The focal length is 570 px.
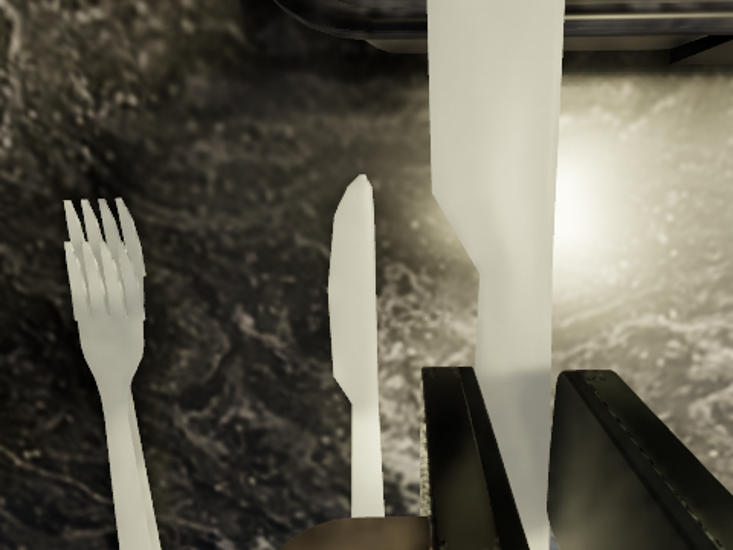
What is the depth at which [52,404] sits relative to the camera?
0.207 meters

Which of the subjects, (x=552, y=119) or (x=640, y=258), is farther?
(x=640, y=258)

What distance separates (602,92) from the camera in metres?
0.176

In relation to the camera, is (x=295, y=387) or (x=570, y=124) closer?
(x=570, y=124)

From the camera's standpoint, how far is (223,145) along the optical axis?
0.619ft

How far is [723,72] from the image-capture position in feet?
0.565

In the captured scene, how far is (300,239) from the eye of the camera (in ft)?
0.628

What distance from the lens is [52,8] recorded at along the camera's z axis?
186 millimetres

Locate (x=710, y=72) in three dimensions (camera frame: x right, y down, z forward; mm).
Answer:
(109, -64, 172)

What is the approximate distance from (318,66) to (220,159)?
1.72 inches

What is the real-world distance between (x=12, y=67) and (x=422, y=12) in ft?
0.499

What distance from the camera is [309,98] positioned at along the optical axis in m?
0.184

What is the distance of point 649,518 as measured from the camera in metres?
0.043

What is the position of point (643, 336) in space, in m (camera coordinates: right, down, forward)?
(0.094, 0.021, 0.187)

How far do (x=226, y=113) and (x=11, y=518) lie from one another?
16.6cm

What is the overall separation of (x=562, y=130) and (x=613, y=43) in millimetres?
29

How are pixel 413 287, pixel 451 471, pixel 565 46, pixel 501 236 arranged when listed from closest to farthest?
pixel 451 471, pixel 501 236, pixel 565 46, pixel 413 287
